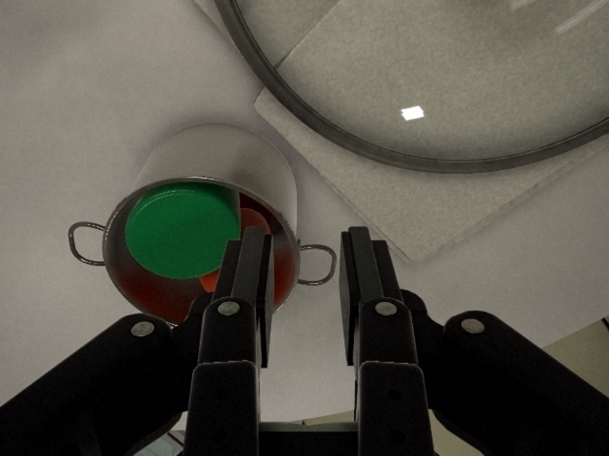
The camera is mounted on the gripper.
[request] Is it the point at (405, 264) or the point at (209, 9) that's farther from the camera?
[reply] The point at (405, 264), by depth.
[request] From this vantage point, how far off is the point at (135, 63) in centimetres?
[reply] The point at (135, 63) sits about 25.7 centimeters away.
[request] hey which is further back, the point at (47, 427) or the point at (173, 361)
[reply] It would be the point at (173, 361).
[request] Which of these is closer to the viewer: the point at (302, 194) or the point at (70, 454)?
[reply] The point at (70, 454), I think.
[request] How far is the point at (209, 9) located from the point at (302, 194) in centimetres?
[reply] ~10.9 centimeters
